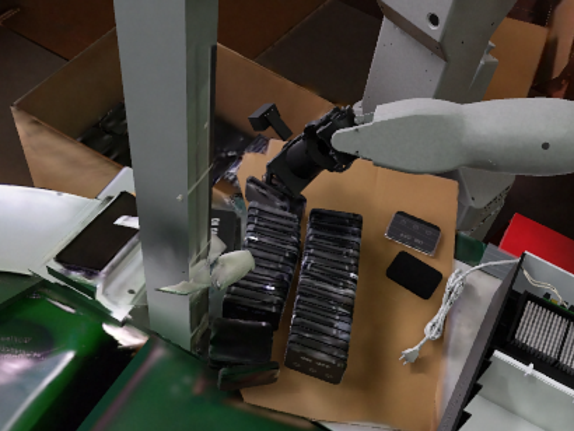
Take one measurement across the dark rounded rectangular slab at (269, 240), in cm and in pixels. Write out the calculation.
Real size ≈ 8.4 cm
Edge pixels: (247, 233), (299, 251)
Size in the image = sqrt((299 - 247)^2 + (251 - 233)^2) = 55 px
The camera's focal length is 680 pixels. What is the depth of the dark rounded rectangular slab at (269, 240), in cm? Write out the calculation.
Distance from the camera = focal length * real size / size in the image = 680 * 8.4 / 55 = 103.9 cm
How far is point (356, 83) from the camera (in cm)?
255.8
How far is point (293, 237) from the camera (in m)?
1.059
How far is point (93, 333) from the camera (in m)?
1.003
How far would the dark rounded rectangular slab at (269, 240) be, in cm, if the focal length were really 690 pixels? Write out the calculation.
Distance from the camera = focal length * real size / size in the image = 690 * 8.4 / 55 = 105.4 cm
